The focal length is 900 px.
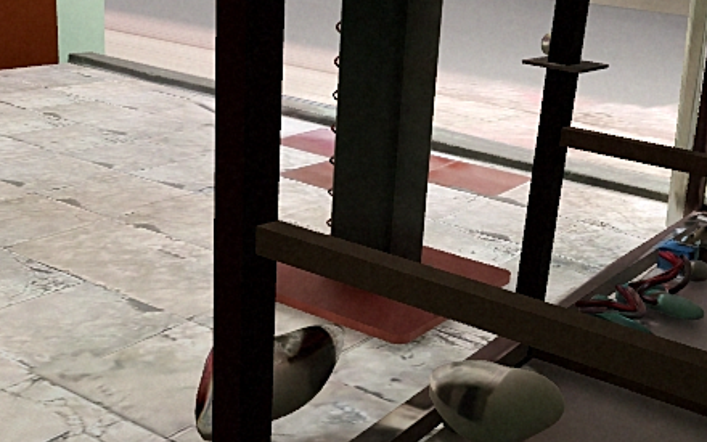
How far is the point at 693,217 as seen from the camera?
7.559 ft

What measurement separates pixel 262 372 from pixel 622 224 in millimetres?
1837

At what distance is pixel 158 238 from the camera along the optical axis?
2.264 m

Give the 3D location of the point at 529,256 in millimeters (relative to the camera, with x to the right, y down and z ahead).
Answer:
(305, 61, 1542)

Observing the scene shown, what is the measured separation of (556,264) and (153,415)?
114.6cm

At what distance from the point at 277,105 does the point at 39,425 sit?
2.655 ft

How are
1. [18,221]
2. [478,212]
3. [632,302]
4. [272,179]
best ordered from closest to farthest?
1. [272,179]
2. [632,302]
3. [18,221]
4. [478,212]

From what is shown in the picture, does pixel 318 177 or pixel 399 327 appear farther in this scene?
pixel 318 177

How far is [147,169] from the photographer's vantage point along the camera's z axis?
2.854 metres

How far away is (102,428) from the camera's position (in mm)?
1441

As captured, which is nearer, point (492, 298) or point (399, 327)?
point (492, 298)

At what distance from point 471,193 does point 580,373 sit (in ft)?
4.279

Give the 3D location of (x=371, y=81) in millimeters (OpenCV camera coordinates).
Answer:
(38, -282, 1820)

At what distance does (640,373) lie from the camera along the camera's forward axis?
2.265 ft

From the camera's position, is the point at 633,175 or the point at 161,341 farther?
the point at 633,175

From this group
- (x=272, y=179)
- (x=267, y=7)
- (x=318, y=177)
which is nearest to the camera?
(x=267, y=7)

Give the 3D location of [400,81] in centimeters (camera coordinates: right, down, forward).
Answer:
(9.5, -27.8, 179.2)

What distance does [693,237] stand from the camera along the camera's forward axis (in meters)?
2.149

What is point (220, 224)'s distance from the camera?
0.924 m

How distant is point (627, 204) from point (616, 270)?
86.7 cm

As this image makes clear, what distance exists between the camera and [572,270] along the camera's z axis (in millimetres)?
2209

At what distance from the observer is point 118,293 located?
193.5cm

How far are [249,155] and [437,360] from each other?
0.926 meters
